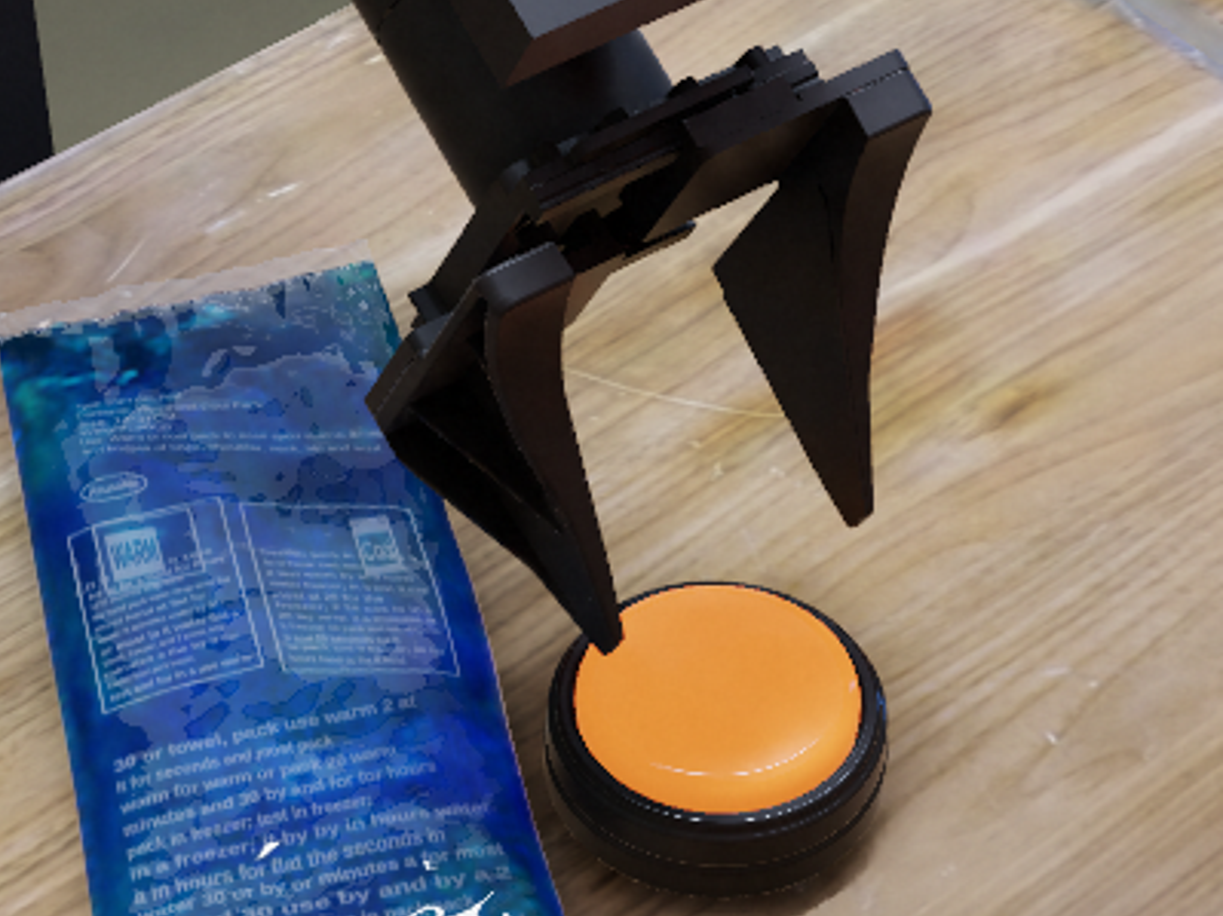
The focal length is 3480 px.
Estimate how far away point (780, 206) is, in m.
0.86
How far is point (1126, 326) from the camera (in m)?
1.03
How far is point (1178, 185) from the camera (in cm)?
106.8
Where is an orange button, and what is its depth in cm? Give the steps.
Position in the image: (749, 715)
Edges: (542, 739), (888, 739)
Apparent size = 888 - 542 = 346 px
Real size ≈ 8.9 cm
Depth = focal length · real size / apparent size = 3480 · 8.9 / 346 = 89.5 cm
